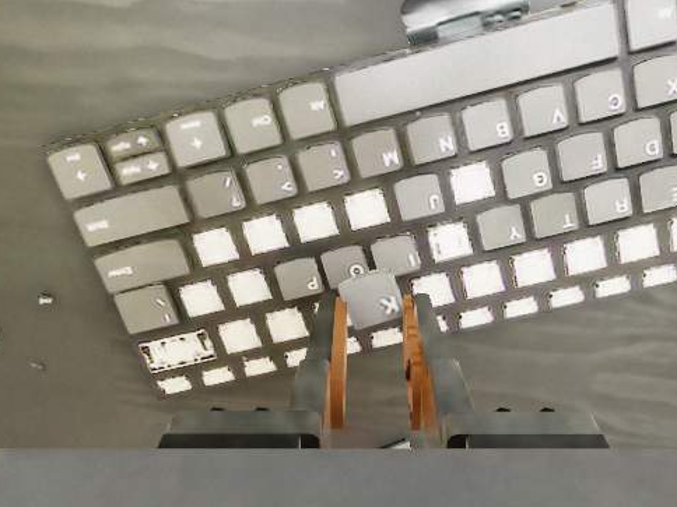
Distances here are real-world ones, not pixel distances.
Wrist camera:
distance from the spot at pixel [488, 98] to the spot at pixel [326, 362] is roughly 116 mm
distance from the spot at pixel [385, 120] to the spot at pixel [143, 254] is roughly 100 mm
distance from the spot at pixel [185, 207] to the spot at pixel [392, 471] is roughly 156 mm
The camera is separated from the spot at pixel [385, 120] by 220 mm.
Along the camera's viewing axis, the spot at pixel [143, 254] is 242 mm out.
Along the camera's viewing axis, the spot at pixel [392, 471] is 98 mm out.
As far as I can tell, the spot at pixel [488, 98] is 215 mm from the camera.
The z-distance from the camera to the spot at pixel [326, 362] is 144 mm.
